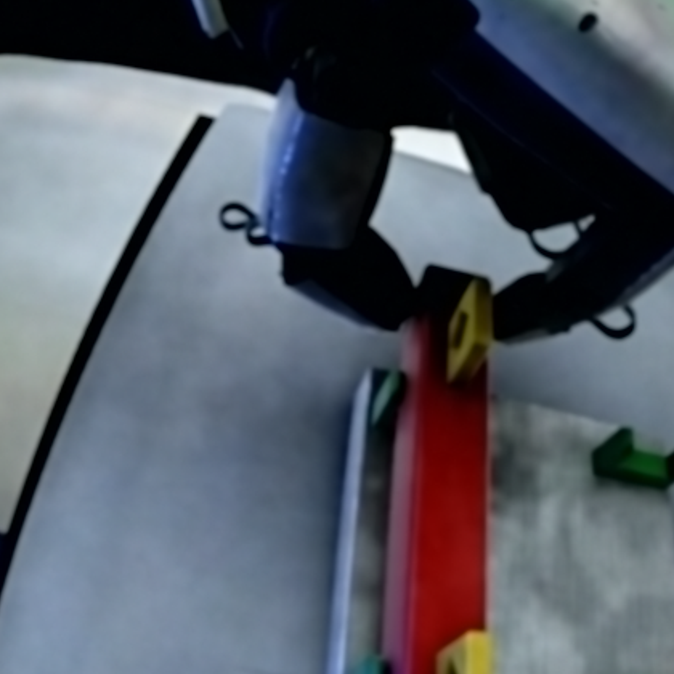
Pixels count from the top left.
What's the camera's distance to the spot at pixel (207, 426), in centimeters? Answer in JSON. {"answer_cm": 24.6}
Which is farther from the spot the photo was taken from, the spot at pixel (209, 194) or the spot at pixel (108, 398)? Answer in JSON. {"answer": "spot at pixel (209, 194)"}
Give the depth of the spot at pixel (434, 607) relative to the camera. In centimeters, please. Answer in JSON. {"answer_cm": 16.0}
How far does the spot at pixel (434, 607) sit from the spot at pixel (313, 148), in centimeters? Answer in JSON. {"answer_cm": 11.4}
